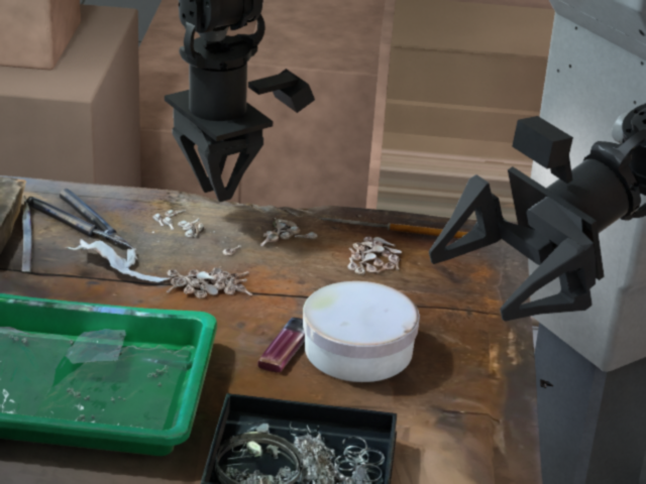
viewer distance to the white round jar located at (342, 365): 1.25 m.
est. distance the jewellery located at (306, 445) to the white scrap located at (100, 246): 0.35 m.
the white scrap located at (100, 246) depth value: 1.39 m.
